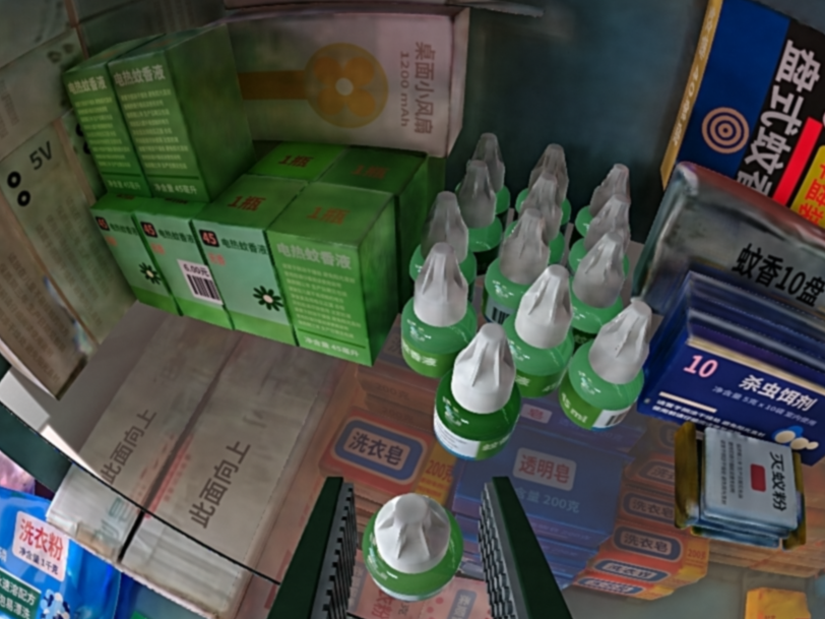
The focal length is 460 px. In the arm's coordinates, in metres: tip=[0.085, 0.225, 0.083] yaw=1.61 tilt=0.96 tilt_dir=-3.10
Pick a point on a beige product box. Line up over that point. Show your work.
Beige product box: at (5, 282)
Going straight down, the gripper lands at: (417, 521)
Gap right in the image: about -0.225 m
Gap up in the image: about 0.103 m
Image right, in the arm's axes = (cos(yaw), sin(yaw)) = (cos(1.61), sin(1.61)) = (-0.039, 0.999)
Image up, in the arm's axes = (-sin(yaw), cos(yaw)) = (-0.999, -0.039)
Move = gap right * image right + gap up * image up = -0.225 * (-0.039, 0.999) + 0.103 * (-0.999, -0.039) = (-0.094, -0.229) m
Target = tip + move = (0.085, 0.225) + (-0.094, -0.229) = (-0.009, -0.004) m
Length of the move = sqrt((-0.094)^2 + (-0.229)^2) = 0.248 m
Lined up before moving (within 0.02 m)? 0.248 >= 0.02, so no
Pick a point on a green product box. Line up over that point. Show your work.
Green product box: at (176, 82)
Going straight down, the gripper lands at: (417, 521)
Gap right in the image: about -0.105 m
Gap up in the image: about 0.154 m
Image right, in the arm's axes = (cos(yaw), sin(yaw)) = (cos(1.61), sin(1.61)) = (-0.039, 0.999)
Image up, in the arm's axes = (-sin(yaw), cos(yaw)) = (-0.999, -0.039)
Move = gap right * image right + gap up * image up = -0.105 * (-0.039, 0.999) + 0.154 * (-0.999, -0.039) = (-0.150, -0.111) m
Target = tip + move = (0.085, 0.225) + (-0.150, -0.111) = (-0.065, 0.114) m
Length of the move = sqrt((-0.150)^2 + (-0.111)^2) = 0.187 m
Lined up before moving (within 0.02 m)? 0.187 >= 0.02, so no
